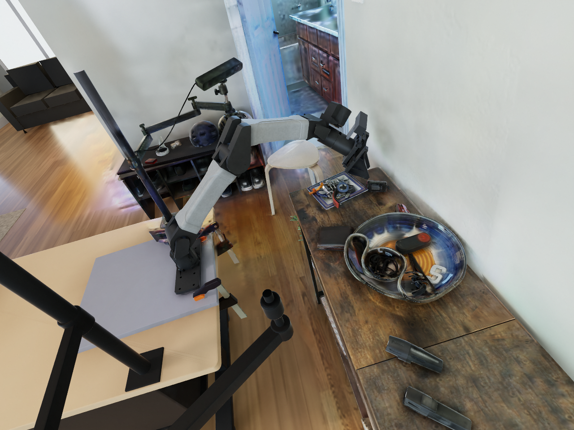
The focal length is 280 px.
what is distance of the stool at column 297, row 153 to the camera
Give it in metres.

1.81 m.

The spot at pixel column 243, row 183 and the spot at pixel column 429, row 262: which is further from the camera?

The spot at pixel column 243, row 183.

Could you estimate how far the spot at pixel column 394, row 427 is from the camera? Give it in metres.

0.50 m.

